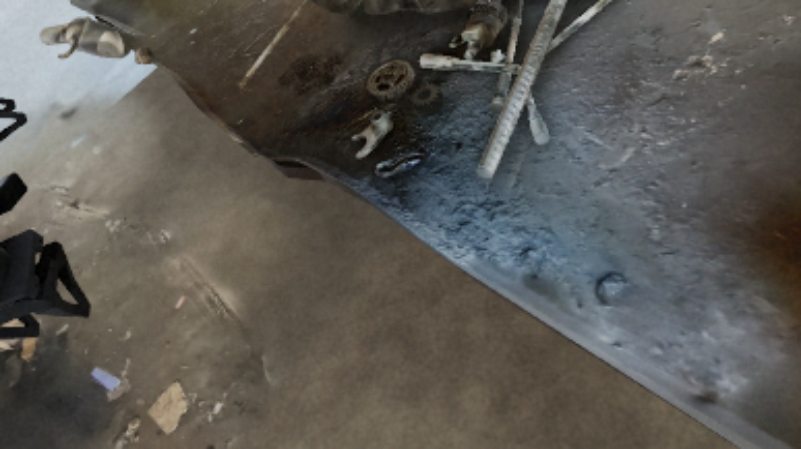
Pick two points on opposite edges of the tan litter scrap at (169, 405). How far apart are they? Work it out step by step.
Actual size ≈ 10.6 cm
Edge pixels: (157, 426), (180, 389)
Apparent size = √((180 - 157)² + (426 - 389)²) = 44 px
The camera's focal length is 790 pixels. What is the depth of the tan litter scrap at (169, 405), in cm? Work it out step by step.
Distance from the camera = focal length · actual size / apparent size = 790 · 10.6 / 44 = 190.3 cm
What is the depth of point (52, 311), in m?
0.69
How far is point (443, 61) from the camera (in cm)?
99.1
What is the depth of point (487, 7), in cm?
99.7
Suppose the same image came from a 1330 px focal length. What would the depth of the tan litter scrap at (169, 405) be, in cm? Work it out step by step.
Distance from the camera = focal length · actual size / apparent size = 1330 · 10.6 / 44 = 320.4 cm
